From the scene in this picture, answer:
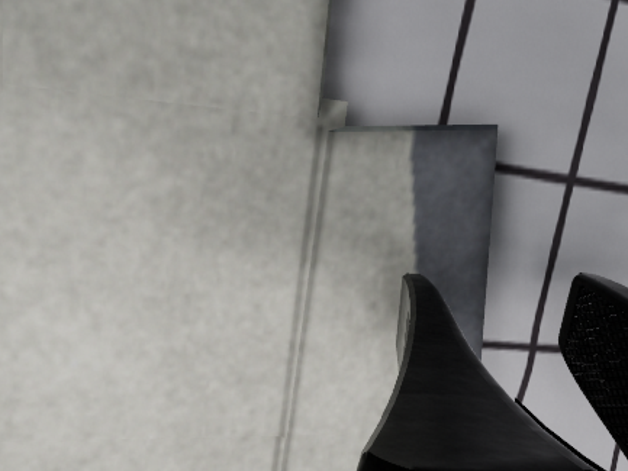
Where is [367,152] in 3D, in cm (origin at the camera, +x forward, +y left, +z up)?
(11.5, -1.3, 2.0)

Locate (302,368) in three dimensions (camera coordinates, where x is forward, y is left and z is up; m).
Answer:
(0.127, 0.003, -0.033)

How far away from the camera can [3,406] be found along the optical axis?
0.114 meters

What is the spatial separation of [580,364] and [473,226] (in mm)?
38

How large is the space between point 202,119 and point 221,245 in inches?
1.13

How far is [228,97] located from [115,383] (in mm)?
70

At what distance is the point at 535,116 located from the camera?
126 mm

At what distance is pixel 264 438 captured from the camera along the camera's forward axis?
0.425ft

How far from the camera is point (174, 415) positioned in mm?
123

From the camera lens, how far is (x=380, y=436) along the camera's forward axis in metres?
0.053

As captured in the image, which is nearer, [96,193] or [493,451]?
[493,451]

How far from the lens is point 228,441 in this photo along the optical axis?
0.128 m

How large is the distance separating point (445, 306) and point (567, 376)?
82 mm

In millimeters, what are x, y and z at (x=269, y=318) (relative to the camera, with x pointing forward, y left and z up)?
(121, 11, -19)

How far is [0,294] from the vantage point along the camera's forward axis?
0.353 ft

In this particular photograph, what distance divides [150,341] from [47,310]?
23 mm

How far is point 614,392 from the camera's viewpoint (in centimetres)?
10.2

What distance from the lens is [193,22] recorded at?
10.0 cm

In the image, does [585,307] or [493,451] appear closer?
[493,451]

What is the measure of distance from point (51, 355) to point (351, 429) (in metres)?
0.075
